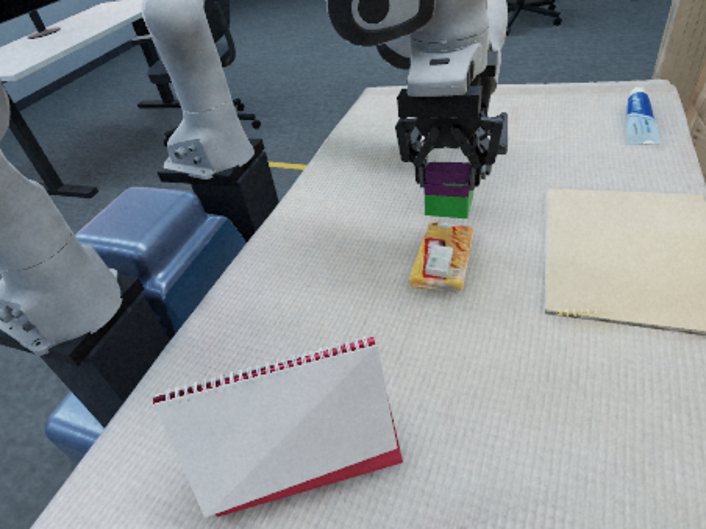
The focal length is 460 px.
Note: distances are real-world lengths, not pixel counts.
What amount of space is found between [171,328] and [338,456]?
57.7 cm

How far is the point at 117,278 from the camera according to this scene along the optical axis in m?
0.777

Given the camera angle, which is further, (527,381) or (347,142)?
(347,142)

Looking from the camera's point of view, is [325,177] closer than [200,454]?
No

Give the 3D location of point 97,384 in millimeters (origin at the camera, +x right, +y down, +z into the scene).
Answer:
(-430, 202, 745)

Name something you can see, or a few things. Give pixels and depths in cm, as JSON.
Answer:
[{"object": "beige square slab", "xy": [669, 283], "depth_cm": 65.5}, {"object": "green block", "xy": [456, 206], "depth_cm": 69.2}, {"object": "purple block", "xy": [433, 172], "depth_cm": 66.7}, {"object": "yellow food box", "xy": [433, 236], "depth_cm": 76.7}]

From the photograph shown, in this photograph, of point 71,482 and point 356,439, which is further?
point 71,482

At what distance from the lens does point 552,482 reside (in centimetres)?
49.2

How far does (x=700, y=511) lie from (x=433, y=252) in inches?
15.96

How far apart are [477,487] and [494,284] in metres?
0.300

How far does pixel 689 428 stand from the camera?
520 millimetres

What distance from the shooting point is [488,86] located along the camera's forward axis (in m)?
0.739

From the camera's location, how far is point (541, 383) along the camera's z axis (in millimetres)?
576

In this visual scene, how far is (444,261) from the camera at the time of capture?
2.300 ft

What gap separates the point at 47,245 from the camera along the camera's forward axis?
1.993ft

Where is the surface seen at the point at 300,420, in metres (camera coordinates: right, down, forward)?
(-0.051, 0.148, 0.440)

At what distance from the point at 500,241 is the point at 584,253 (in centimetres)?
11.9

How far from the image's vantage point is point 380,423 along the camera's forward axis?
0.474 meters
